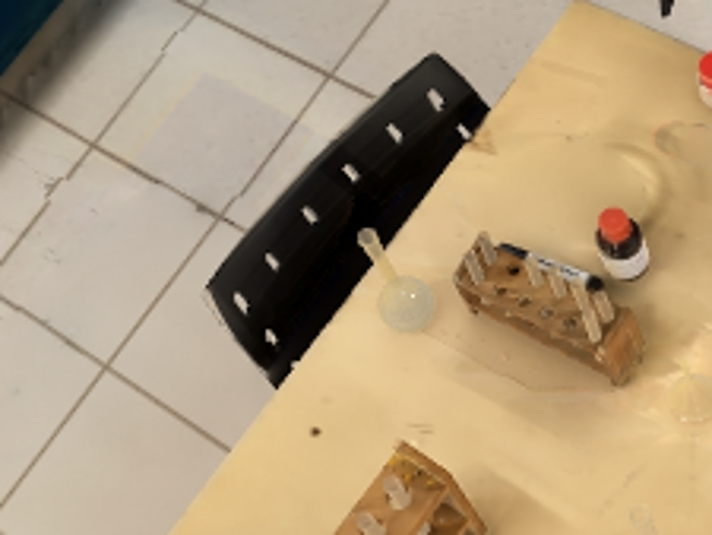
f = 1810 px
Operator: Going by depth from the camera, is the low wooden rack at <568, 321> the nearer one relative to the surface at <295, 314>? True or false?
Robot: True.
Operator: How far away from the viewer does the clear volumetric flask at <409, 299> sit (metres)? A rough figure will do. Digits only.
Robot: 1.9
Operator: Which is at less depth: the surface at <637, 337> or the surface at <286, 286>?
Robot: surface at <637, 337>
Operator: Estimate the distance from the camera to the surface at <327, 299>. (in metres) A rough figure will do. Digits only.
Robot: 2.2
